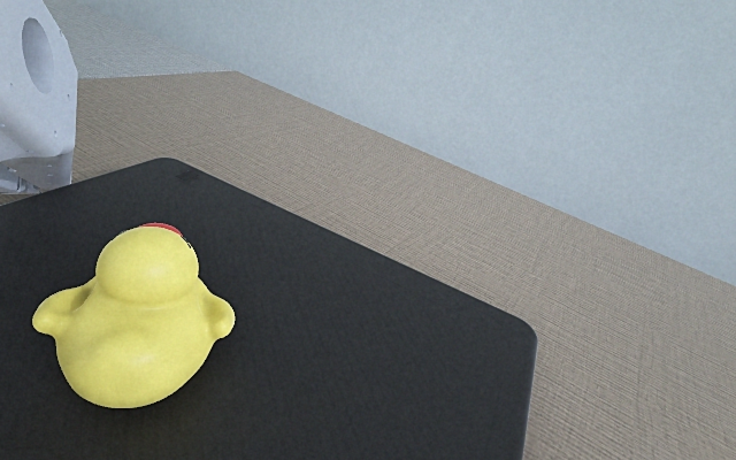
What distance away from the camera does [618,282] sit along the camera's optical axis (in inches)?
8.46

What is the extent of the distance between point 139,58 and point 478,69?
25.7cm

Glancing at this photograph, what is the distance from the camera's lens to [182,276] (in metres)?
0.080

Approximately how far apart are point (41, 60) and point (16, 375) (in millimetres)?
67

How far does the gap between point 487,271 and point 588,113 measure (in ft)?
0.431

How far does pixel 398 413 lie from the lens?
3.72 inches

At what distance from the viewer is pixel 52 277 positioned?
0.103 m

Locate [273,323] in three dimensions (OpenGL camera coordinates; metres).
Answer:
(-0.023, -0.023, -0.108)

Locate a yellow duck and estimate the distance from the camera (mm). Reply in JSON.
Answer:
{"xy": [155, 315], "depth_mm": 78}

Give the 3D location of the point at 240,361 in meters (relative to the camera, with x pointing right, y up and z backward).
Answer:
(-0.028, -0.029, -0.096)

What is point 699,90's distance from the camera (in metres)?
0.226

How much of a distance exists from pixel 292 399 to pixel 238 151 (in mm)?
175

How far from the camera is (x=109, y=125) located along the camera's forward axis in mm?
225

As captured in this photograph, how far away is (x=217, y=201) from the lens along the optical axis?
149mm

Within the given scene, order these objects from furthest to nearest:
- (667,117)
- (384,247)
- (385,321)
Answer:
(667,117), (384,247), (385,321)

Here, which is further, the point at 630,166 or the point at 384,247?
the point at 630,166

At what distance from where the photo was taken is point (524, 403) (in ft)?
0.348

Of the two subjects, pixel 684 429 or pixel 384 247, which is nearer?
pixel 684 429
